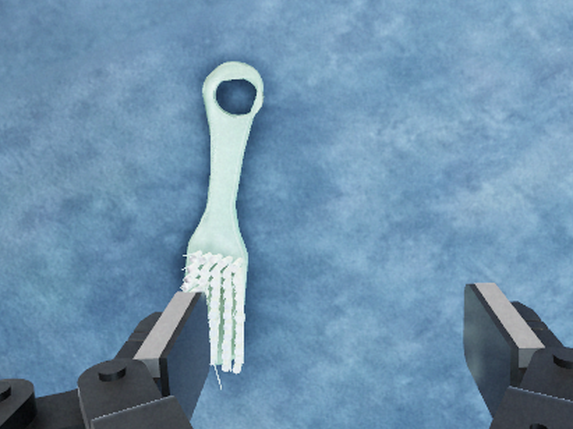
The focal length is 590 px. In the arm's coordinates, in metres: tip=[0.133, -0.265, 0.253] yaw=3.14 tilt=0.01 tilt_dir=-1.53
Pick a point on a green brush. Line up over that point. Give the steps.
Green brush: pixel (223, 270)
Where the gripper would land: (330, 194)
Gap right in the image ≈ -0.057 m
Gap up in the image ≈ -0.037 m
Image right, in the arm's axes = (cos(yaw), sin(yaw)) = (cos(3.14), sin(3.14)) = (-1.000, 0.002)
Image up, in the arm's axes = (-sin(yaw), cos(yaw)) = (-0.002, -1.000)
Move = gap right * image right + gap up * image up = -0.057 * (-1.000, 0.002) + (-0.037) * (-0.002, -1.000) = (0.057, 0.037) m
Target = tip + move = (0.133, -0.265) + (0.057, 0.037) = (0.190, -0.228) m
Length of the move = sqrt(0.057^2 + 0.037^2) = 0.068 m
Lined up to begin with (within 0.02 m)? 0.068 >= 0.02, so no
